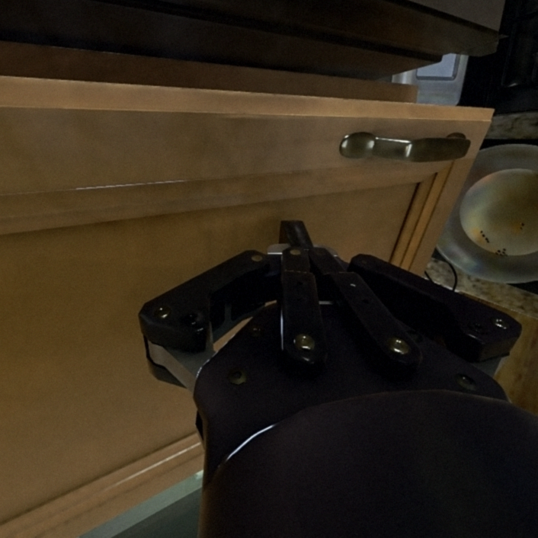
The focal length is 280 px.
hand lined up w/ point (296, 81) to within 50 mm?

nope

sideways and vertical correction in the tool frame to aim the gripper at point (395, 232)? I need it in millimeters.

Move 109 mm right and 34 mm down.

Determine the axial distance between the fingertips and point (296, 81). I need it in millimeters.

Estimated 119 mm.

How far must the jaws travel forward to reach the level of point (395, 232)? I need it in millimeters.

74 mm forward.

